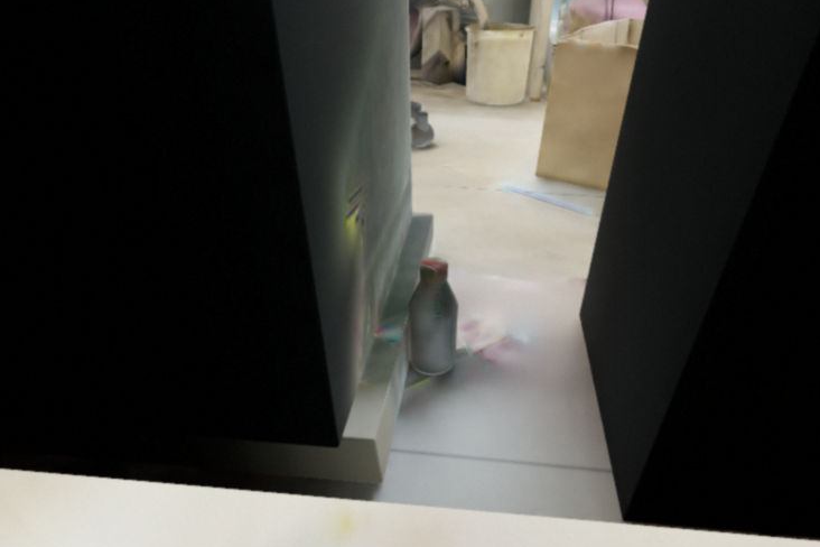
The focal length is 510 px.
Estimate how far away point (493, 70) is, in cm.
147.4
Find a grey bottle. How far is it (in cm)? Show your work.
Pixel: (425, 314)
Edge pixels: (433, 257), (433, 375)
Apparent size = 375 − 257 = 118 px
True size ≈ 12.9 cm
Depth = focal length × true size / apparent size = 510 × 12.9 / 118 = 55.8 cm
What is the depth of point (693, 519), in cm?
41.7
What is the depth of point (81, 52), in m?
0.247
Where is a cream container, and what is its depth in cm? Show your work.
Pixel: (488, 83)
Edge pixels: (467, 63), (528, 63)
Apparent size = 528 − 467 = 61 px
True size ≈ 17.8 cm
Depth = focal length × true size / apparent size = 510 × 17.8 / 61 = 148.8 cm
